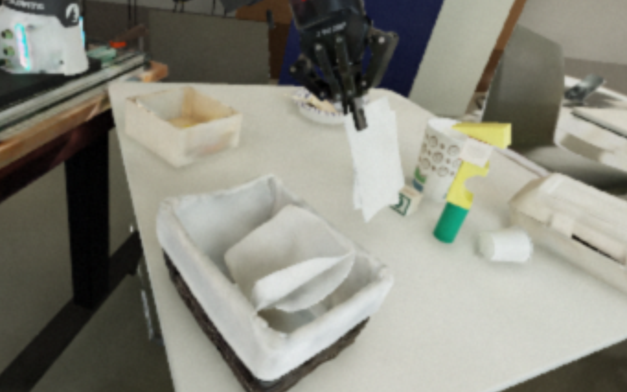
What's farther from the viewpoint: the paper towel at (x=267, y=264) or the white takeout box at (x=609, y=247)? The white takeout box.
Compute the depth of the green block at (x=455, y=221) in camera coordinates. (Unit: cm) 57 cm.
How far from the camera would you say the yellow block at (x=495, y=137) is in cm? 50 cm.
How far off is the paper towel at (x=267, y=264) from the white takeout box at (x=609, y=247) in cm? 44 cm.
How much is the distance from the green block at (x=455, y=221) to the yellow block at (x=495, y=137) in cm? 13 cm.
